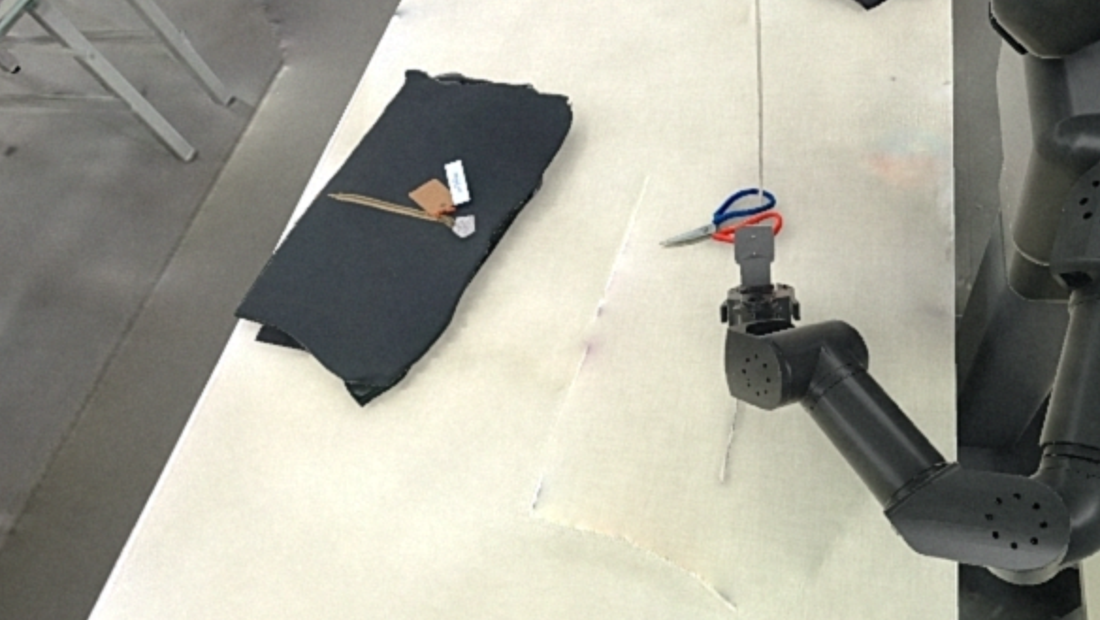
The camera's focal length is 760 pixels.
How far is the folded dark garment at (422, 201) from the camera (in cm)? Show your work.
Real size ≈ 62.1 cm
Edge pixels: (314, 357), (506, 82)
Size in pixels = √((506 − 314)² + (357 − 82)²) = 335 px
Depth = focal length × real size ÷ size in pixels = 760 × 62.1 ÷ 335 = 140.9 cm
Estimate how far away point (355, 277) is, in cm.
128.2
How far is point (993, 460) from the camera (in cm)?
150.1
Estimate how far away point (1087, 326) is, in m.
0.673
